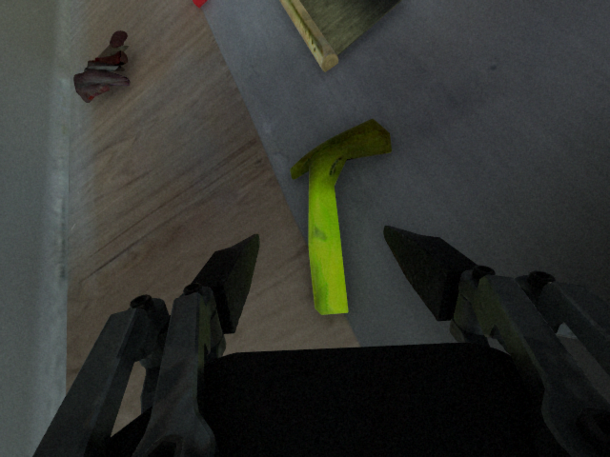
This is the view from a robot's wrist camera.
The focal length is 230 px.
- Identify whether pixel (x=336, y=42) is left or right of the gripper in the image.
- Right.
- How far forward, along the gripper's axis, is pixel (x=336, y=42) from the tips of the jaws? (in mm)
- 142 millimetres.
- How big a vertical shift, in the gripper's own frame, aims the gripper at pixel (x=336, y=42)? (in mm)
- Up 136 millimetres.
